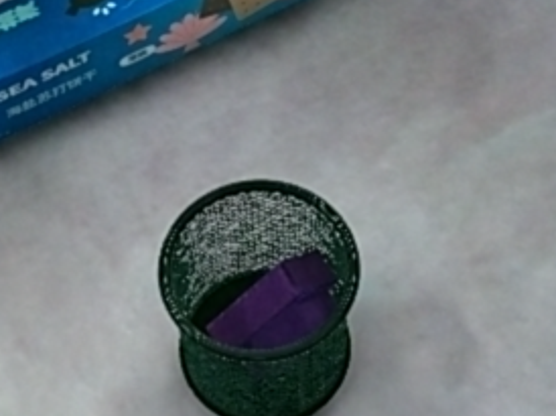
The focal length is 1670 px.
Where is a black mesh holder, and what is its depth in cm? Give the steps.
Pixel: (240, 404)
Edge pixels: (162, 303), (352, 303)
Apparent span = 352 - 162 = 190 px
True span ≈ 8.4 cm
Distance from the camera = focal length * true span / apparent span = 1670 * 8.4 / 190 = 73.8 cm
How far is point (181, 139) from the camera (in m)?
0.890
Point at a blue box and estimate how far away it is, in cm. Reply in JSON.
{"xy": [76, 37], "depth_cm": 86.0}
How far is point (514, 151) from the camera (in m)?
0.865
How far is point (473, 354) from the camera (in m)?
0.822
